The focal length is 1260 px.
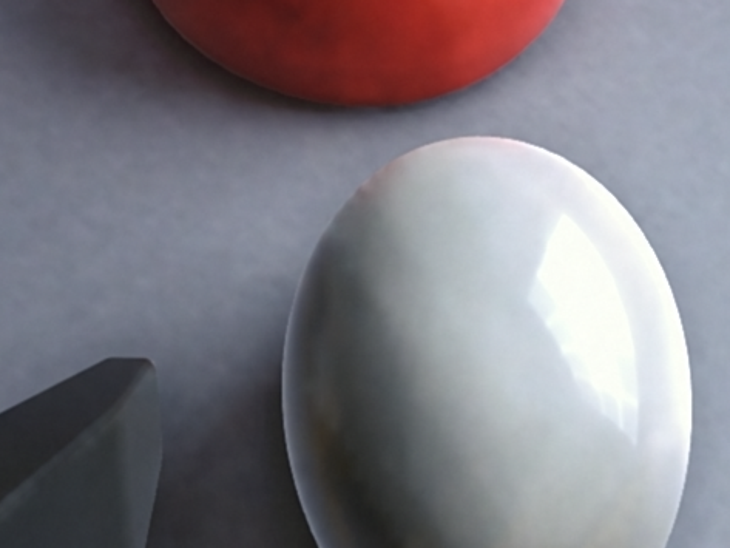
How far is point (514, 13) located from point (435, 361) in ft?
0.215

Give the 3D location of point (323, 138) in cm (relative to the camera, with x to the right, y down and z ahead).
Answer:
(-0.5, -1.8, 16.4)

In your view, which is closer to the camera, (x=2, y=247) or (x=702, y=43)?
(x=2, y=247)

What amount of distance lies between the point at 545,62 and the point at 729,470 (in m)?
0.061

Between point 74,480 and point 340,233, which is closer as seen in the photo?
point 74,480

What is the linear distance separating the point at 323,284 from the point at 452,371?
1.8cm

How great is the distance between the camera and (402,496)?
0.108 meters

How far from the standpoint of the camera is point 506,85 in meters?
0.171

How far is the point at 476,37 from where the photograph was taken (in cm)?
15.8

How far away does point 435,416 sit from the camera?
107 mm

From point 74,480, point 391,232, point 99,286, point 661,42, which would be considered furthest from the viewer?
point 661,42

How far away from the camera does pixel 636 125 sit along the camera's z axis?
0.170 m

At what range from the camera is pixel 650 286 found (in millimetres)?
117

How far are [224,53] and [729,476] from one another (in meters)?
0.082

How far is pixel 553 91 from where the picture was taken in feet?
0.563

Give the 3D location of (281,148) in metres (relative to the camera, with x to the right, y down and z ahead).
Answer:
(-0.011, -0.016, 0.163)

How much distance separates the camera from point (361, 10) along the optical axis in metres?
0.150
